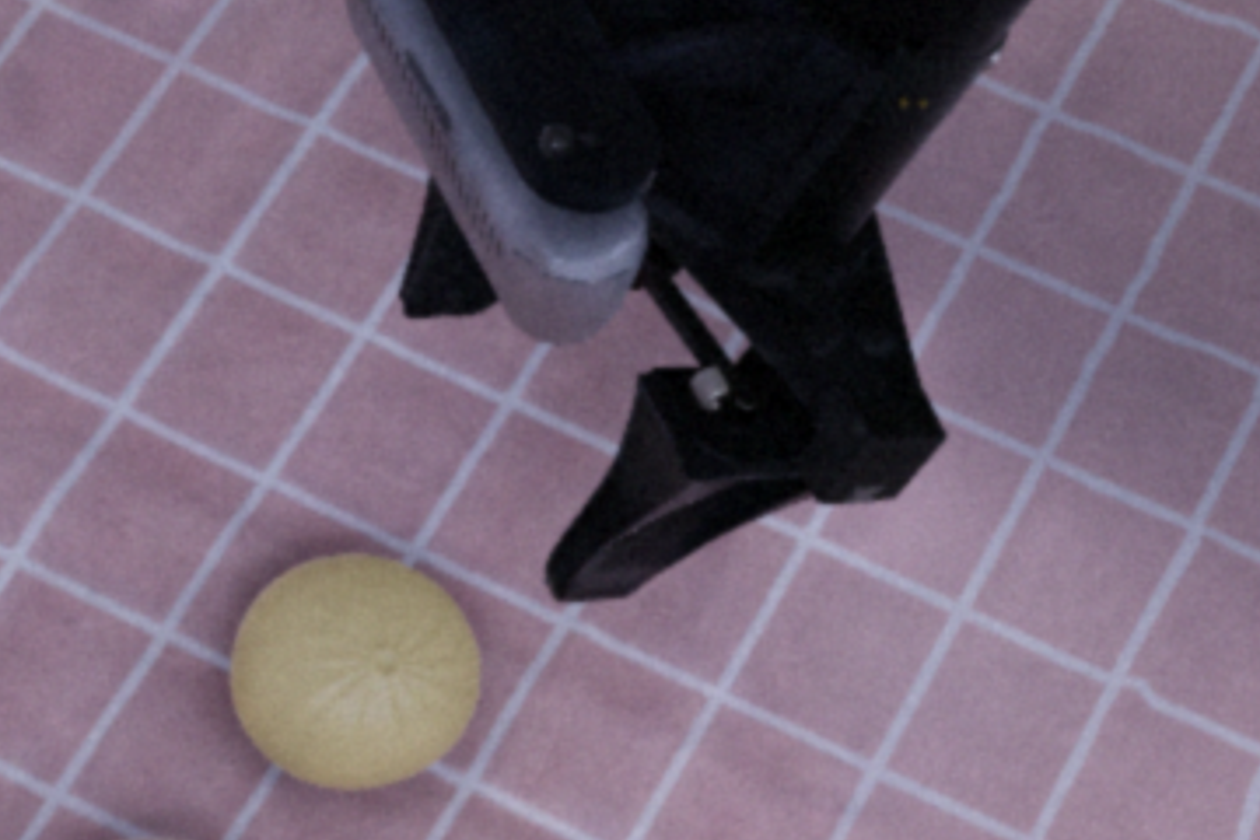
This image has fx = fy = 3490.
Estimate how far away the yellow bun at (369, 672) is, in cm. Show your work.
Real span ≈ 5.4 cm
Opposite edges: (231, 672), (479, 672)
Span in pixels = 479 − 231 = 248 px
Depth = focal length × real span / span in pixels = 3490 × 5.4 / 248 = 76.0 cm
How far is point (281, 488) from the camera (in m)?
0.810
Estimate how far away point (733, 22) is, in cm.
60.0
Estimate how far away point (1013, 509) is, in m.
0.815
